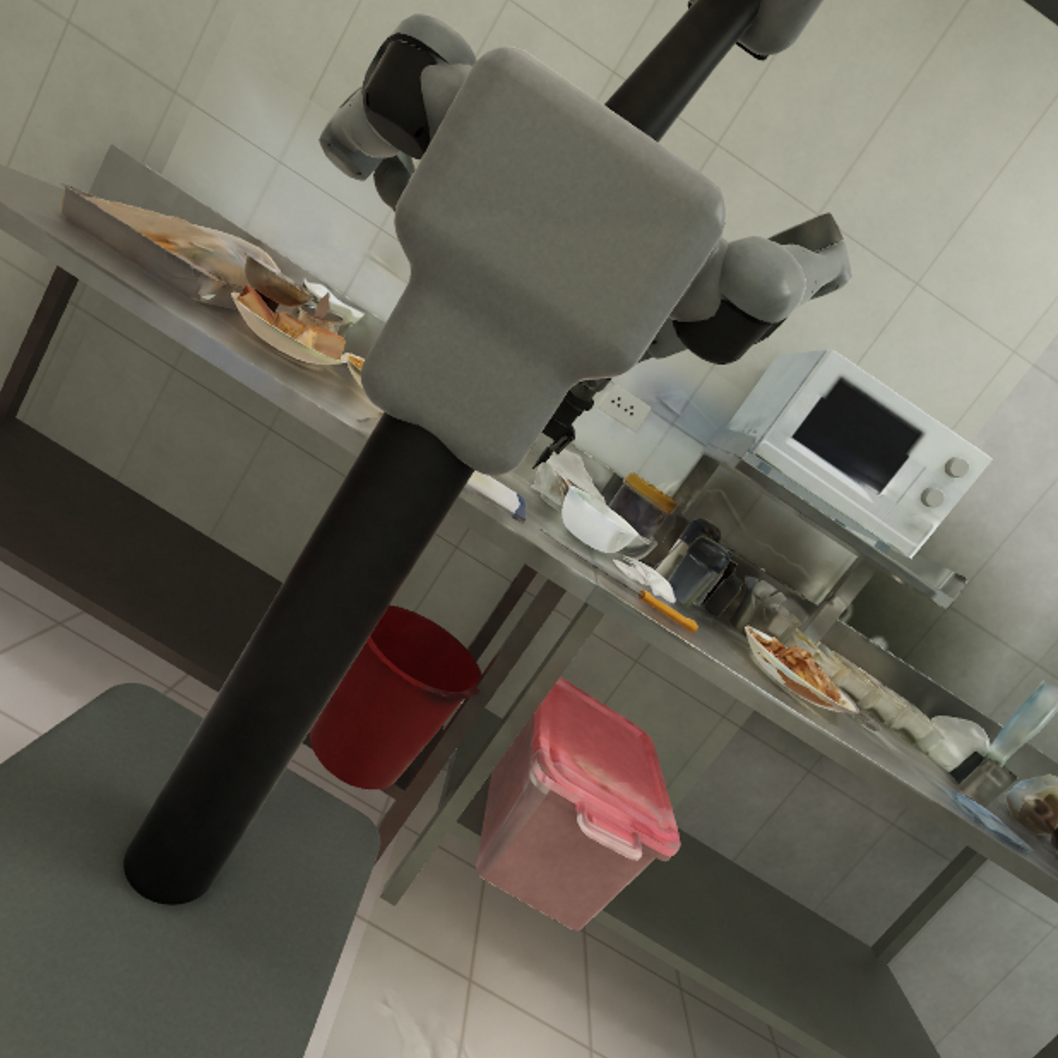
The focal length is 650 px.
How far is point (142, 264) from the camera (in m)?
1.284
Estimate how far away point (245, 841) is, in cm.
103.3
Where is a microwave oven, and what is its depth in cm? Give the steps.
Location: (873, 487)
Endpoints: (757, 383), (948, 513)
Apparent size = √((948 − 757)² + (513 − 383)²) = 231 px
Actual size ≈ 49.2 cm
Distance = focal length × actual size / apparent size = 650 × 49.2 / 231 = 138.4 cm
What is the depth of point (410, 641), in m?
1.441
